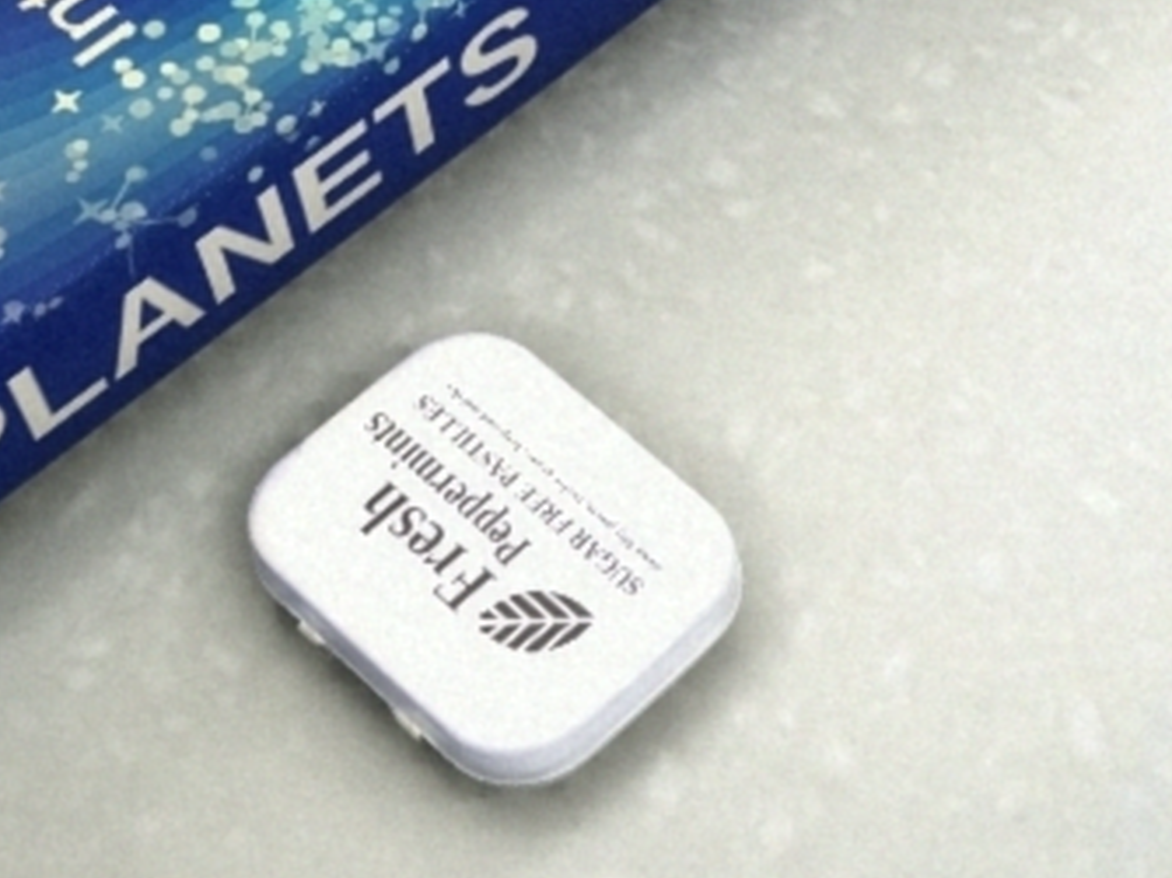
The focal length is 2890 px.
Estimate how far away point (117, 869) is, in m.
0.378
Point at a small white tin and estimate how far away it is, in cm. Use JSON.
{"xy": [470, 512], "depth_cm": 38.9}
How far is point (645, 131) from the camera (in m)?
0.441
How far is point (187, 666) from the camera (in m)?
0.393
